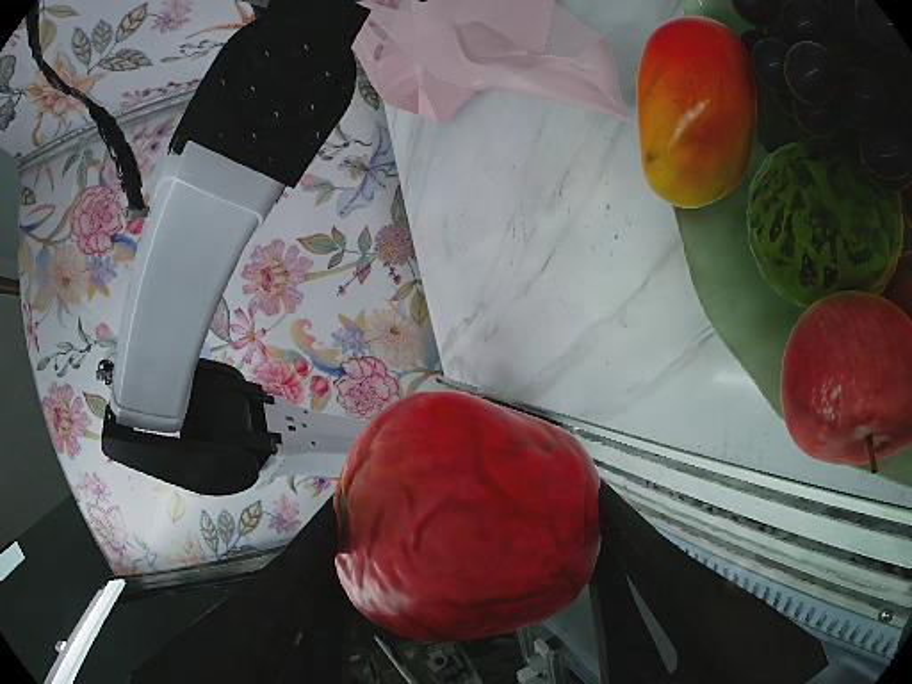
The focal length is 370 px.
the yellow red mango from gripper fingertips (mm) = 137
